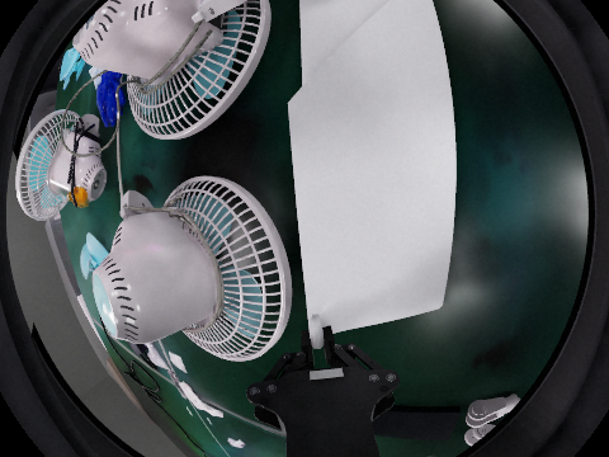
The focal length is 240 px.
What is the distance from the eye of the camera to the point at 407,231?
17.0 centimetres

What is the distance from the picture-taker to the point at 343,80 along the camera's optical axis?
146 millimetres

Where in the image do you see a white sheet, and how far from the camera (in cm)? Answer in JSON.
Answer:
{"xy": [355, 193], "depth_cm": 16.5}

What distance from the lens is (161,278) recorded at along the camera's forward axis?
16.3 centimetres

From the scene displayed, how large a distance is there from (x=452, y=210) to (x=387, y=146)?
7.4cm

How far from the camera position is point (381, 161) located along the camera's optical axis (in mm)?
159

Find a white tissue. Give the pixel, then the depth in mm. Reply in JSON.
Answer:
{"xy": [190, 397], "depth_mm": 438}

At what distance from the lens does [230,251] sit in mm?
200

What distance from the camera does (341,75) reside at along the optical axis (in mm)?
145

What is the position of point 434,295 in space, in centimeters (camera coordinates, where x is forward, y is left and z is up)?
(18.4, -11.2, -5.8)

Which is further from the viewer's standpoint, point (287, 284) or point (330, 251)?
point (287, 284)

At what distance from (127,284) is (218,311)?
84 mm

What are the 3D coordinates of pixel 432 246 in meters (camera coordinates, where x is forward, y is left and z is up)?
(0.174, -0.101, -0.015)

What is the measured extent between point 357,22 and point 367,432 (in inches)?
11.09

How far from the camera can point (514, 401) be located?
0.546 ft

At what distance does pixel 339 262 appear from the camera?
17.6 centimetres

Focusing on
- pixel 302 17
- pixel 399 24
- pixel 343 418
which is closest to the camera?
pixel 343 418

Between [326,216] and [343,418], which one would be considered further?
[326,216]

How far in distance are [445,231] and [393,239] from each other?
0.154ft

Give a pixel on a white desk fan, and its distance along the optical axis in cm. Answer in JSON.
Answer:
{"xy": [160, 14], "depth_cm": 10.2}
